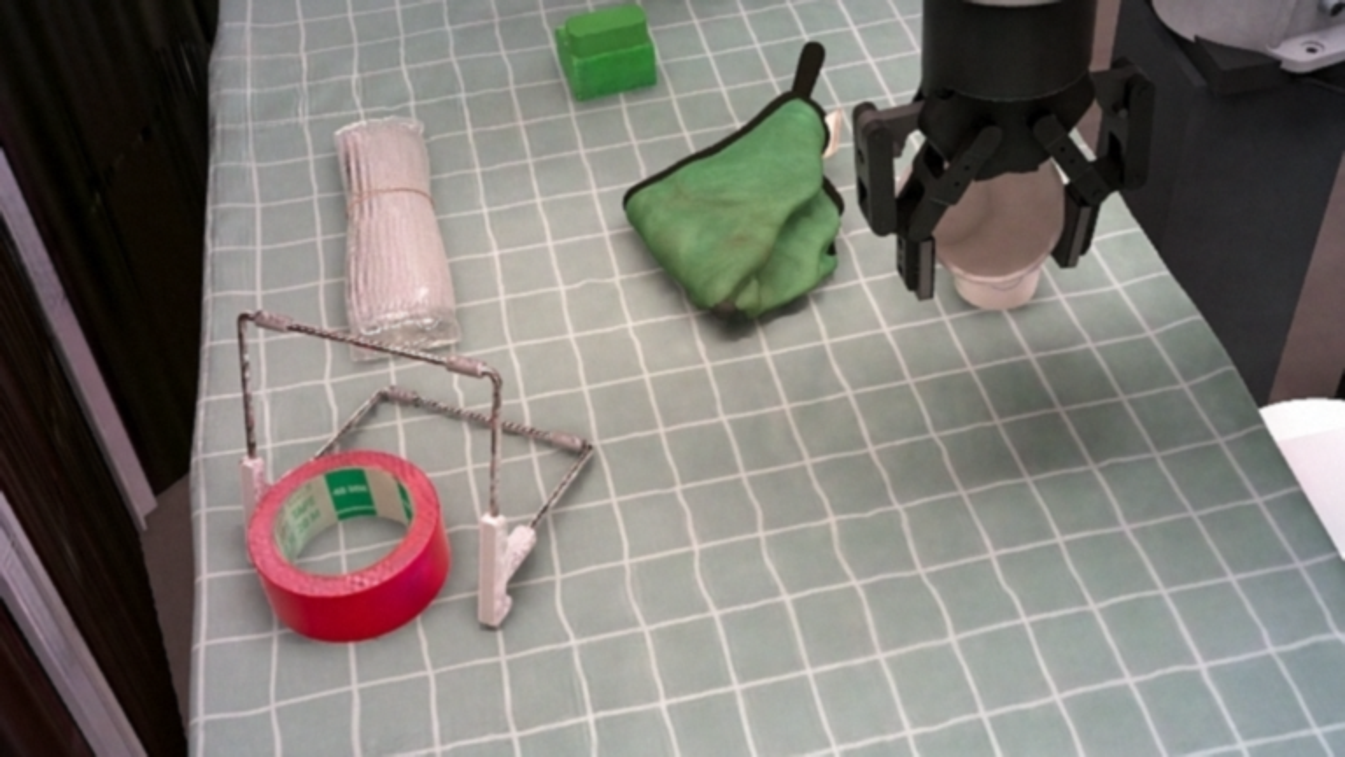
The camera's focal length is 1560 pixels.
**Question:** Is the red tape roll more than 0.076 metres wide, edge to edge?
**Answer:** yes

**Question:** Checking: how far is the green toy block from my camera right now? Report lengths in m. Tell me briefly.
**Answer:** 1.162 metres, roughly.

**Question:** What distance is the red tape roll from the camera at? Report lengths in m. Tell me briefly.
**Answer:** That's 0.866 metres.

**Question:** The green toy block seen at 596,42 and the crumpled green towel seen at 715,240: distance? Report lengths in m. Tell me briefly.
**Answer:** About 0.244 metres apart.

